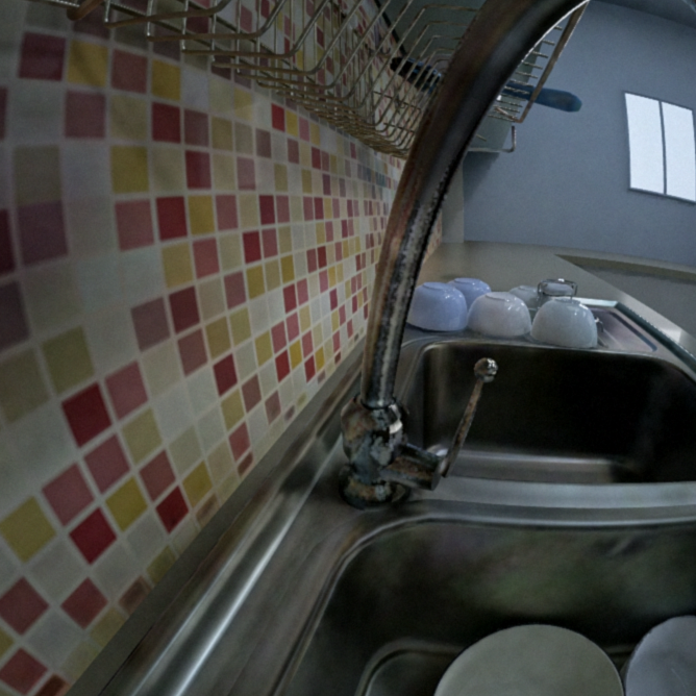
**If you stretched a string from the white bowl at (556, 314) straight to the tarnished tap spout at (421, 203), how long would it be (cm)? Answer in a sentence.**
The white bowl at (556, 314) and the tarnished tap spout at (421, 203) sit about 42.9cm from each other.

**Estimate the camera's range to the white bowl at (556, 314). I need it in cm. Answer in a sentence.**
Relative to the camera, the white bowl at (556, 314) sits at a depth of 45.6cm.

**Depth reading at the tarnished metal tap at (370, 438) (cm)? Answer in a sentence.**
Along the camera's viewing axis, the tarnished metal tap at (370, 438) is 20.3cm out.

**From this vantage point, how far off is the pale pink bowl at (490, 309) (cm)? Answer in a sentence.**
The pale pink bowl at (490, 309) appears at a camera distance of 53.4cm.

**Compute the depth of the periwinkle blue bowl at (442, 303) in camera coordinates. I need it in cm. Answer in a sentence.**
By my estimate, the periwinkle blue bowl at (442, 303) is 54.4cm from the camera.

**What is the direct line distance between the tarnished metal tap at (370, 438) and the pale pink bowl at (490, 309) (cm)? Answer in a sentence.**
The Euclidean distance from the tarnished metal tap at (370, 438) to the pale pink bowl at (490, 309) measures 40.7cm.

**Depth reading at the tarnished tap spout at (421, 203) (cm)? Answer in a sentence.**
The camera is separated from the tarnished tap spout at (421, 203) by 12.2cm.

**Taking the metal wire dish rack at (345, 24) as the closer one, how much farther is the surface at (445, 342) (cm)? Answer in a sentence.**
The front-to-back separation from the metal wire dish rack at (345, 24) back to the surface at (445, 342) is 36.3cm.

